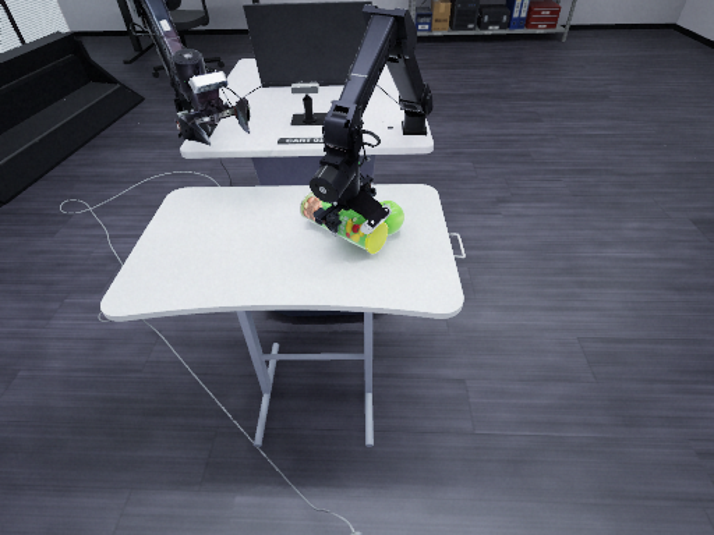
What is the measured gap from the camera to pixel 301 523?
3.688ft

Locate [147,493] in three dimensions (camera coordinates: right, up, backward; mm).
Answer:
(-595, -642, -1187)

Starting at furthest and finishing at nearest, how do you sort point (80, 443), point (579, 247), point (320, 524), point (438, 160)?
point (438, 160), point (579, 247), point (80, 443), point (320, 524)

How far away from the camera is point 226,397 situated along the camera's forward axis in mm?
1406

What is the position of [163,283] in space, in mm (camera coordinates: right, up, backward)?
(-399, -33, -866)

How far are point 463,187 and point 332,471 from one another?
1674mm

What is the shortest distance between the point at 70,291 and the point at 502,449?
1805 mm

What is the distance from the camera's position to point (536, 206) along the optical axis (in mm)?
2191

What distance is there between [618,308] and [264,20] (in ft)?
5.41

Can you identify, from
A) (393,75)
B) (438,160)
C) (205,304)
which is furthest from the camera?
(438,160)

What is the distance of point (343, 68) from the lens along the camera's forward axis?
139.3cm

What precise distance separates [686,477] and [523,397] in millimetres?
463

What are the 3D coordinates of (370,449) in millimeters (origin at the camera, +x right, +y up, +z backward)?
(40, -551, -1267)

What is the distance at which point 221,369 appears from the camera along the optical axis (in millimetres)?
1488

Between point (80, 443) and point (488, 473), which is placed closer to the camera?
point (488, 473)

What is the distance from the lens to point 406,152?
113.7 centimetres

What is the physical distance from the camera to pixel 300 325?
1.63 metres

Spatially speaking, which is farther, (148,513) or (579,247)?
(579,247)

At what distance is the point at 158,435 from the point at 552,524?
1.17m

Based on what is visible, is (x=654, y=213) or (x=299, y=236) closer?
(x=299, y=236)

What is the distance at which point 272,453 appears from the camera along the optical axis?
1264mm

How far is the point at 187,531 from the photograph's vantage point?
1115 millimetres

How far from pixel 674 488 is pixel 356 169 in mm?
1255
